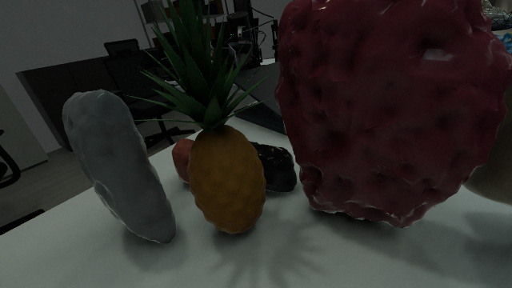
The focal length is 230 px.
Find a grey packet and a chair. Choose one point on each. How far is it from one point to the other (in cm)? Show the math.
Grey packet: at (92, 122), depth ≈ 18.3 cm
Chair: at (9, 158), depth ≈ 135.3 cm
Difference in the image plane ≈ 133.4 cm
Depth difference = 135.3 − 18.3 = 117.0 cm
Distance = √(difference in the image plane² + depth difference²) = √(133.4² + 117.0²) = 177.4 cm
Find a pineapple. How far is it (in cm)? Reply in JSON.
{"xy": [217, 154], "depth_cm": 19.2}
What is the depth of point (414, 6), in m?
0.126
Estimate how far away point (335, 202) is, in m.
0.220
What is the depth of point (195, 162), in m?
0.200
